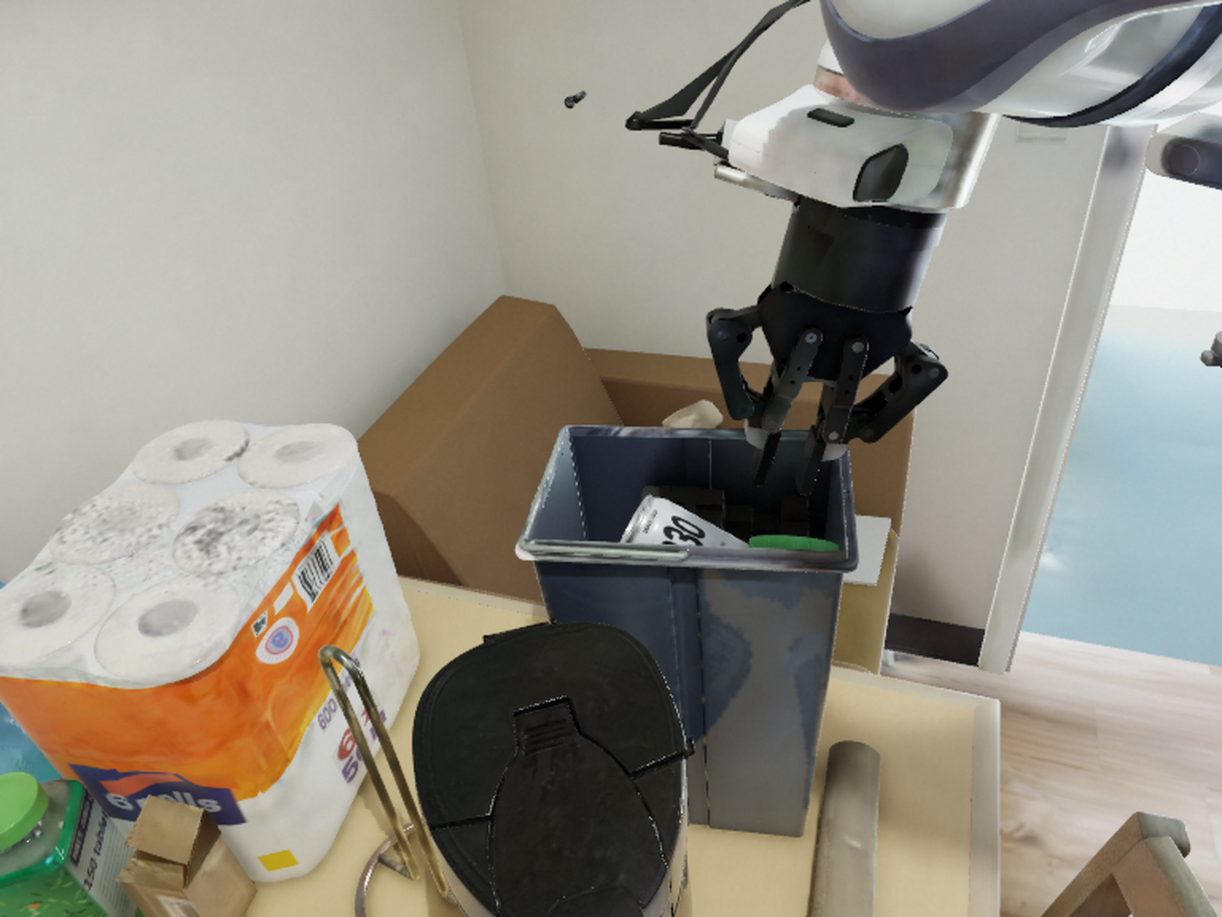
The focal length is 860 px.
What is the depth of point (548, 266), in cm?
163.8
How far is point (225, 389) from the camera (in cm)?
104.5
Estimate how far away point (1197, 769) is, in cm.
161.5
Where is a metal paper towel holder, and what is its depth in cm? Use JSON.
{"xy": [354, 671], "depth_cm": 57.3}
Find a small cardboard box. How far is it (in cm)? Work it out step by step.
Position in the image: (167, 882)
Edge pixels: (133, 851), (252, 882)
Apparent size = sqrt((252 - 133)^2 + (882 - 851)^2) = 123 px
Actual size: about 10.4 cm
Depth = focal length * actual size / apparent size = 860 * 10.4 / 123 = 72.7 cm
